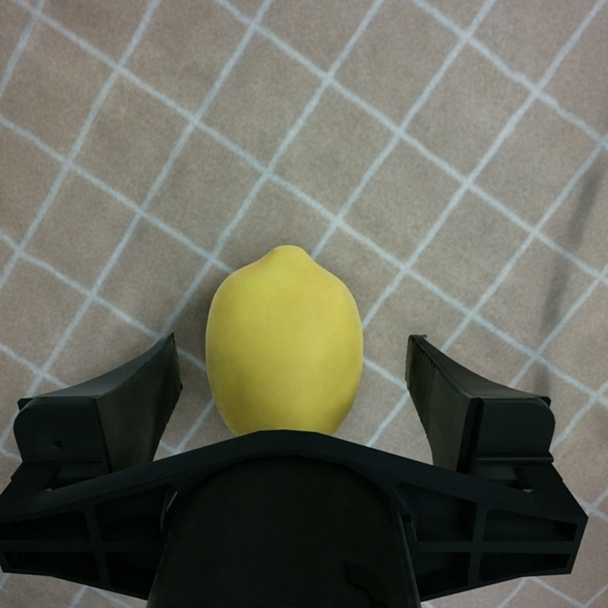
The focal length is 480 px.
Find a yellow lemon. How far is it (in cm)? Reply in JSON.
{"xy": [281, 345], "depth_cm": 16.7}
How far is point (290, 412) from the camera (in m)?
0.17
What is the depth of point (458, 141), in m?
0.21
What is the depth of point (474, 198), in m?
0.22
